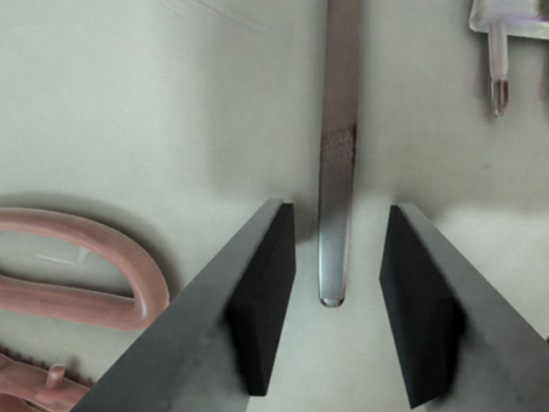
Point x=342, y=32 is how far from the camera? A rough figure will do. 3 in
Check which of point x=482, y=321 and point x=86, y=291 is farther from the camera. point x=86, y=291
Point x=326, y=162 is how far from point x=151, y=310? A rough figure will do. 3 in
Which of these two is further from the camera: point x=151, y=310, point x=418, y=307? point x=151, y=310
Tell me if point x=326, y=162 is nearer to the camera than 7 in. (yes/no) yes
